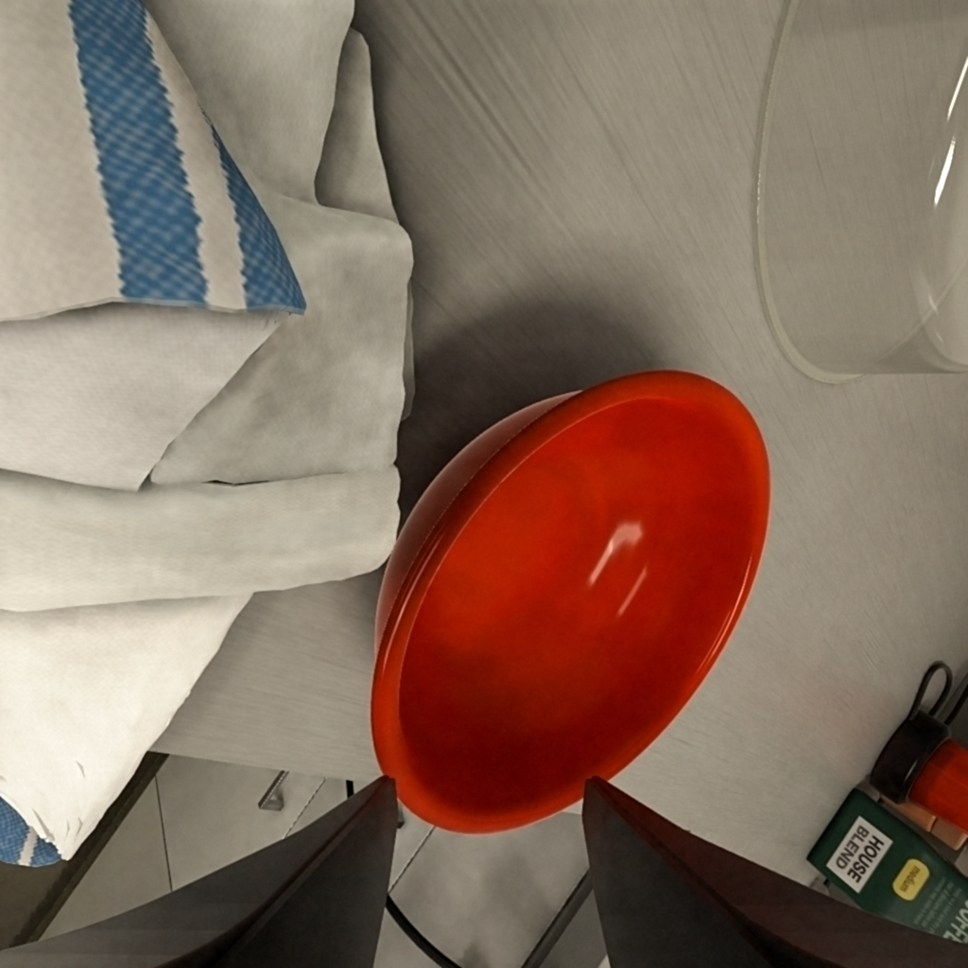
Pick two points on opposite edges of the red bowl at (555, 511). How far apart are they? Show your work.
Physical span ≈ 15.2 cm
Edges: (412, 813), (704, 376)
Apparent span = √((704 - 412)² + (813 - 376)²) = 526 px
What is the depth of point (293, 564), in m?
0.122
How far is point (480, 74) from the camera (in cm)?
16.0
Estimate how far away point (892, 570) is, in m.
0.511
